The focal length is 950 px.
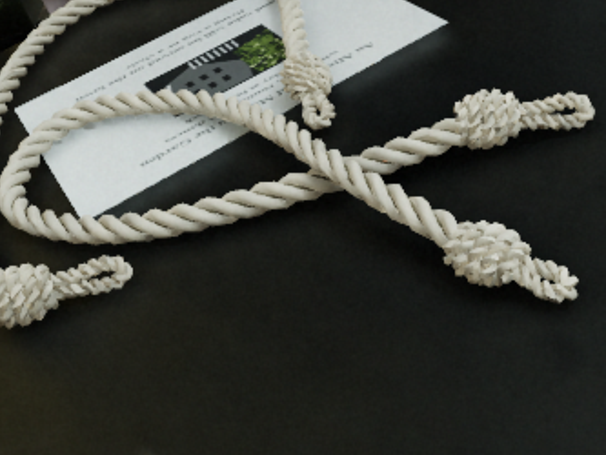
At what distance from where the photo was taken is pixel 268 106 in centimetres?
40.7

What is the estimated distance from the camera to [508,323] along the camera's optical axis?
0.888 feet

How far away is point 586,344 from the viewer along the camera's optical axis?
25.5cm

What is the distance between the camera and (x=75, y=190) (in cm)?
40.5

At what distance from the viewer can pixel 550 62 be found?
36.8 centimetres

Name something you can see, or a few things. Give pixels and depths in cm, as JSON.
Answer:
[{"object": "white rope", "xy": [495, 242], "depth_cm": 27.6}]

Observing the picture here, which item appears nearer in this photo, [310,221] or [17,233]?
[310,221]

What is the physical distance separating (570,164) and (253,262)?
0.11 meters

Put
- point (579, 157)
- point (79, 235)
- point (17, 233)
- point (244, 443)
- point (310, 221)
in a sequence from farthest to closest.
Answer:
point (17, 233) > point (79, 235) > point (310, 221) > point (579, 157) > point (244, 443)

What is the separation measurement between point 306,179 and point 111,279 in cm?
7.7

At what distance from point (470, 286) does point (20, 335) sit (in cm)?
16.0

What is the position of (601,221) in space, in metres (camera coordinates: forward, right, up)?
(0.290, 0.094, 0.002)

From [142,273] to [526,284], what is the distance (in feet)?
0.47

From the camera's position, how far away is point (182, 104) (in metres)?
0.42

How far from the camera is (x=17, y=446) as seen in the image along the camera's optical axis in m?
0.30

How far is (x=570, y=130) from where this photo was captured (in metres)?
0.33

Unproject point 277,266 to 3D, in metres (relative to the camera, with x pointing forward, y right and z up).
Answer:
(0.326, -0.008, -0.013)

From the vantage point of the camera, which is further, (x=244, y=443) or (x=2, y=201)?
(x=2, y=201)
